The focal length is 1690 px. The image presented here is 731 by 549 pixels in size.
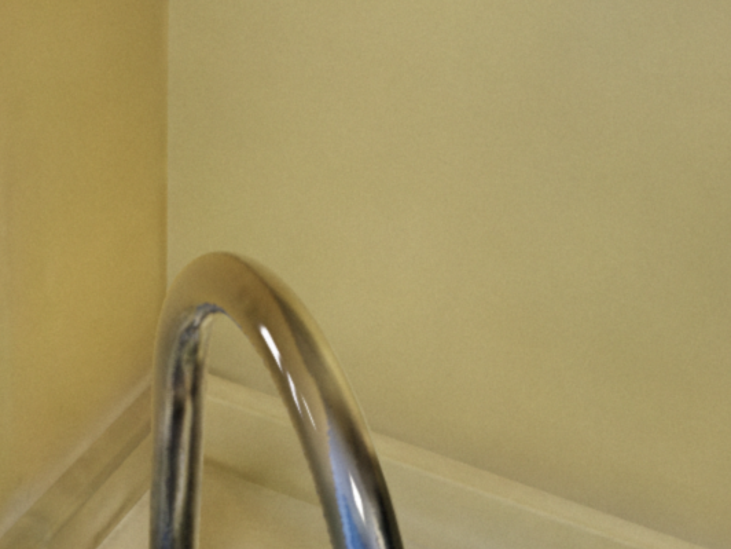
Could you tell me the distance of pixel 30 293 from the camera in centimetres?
75.8

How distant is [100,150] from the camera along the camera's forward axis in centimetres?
77.8

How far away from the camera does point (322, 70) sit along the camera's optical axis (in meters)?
0.777

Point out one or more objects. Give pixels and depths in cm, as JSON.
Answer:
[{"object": "swivel spout", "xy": [201, 289], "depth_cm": 52.6}]

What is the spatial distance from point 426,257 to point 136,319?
16.1cm

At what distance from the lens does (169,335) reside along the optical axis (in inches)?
22.62

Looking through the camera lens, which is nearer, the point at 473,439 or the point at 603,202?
the point at 603,202

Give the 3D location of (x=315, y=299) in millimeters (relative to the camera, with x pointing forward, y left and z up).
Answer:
(847, 25, -12)

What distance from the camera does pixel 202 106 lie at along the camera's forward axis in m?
0.817

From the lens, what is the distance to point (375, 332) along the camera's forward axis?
0.841 meters

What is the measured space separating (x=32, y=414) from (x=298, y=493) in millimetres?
167

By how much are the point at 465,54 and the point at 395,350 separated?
17.0 cm

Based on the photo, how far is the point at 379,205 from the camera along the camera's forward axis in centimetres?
80.1

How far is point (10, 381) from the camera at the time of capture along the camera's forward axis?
2.509ft

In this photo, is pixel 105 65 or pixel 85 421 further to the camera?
pixel 85 421

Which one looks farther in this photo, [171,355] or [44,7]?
[44,7]

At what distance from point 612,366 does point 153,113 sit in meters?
0.250

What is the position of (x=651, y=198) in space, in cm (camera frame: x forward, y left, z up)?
(73.7, -12.4, 3.3)
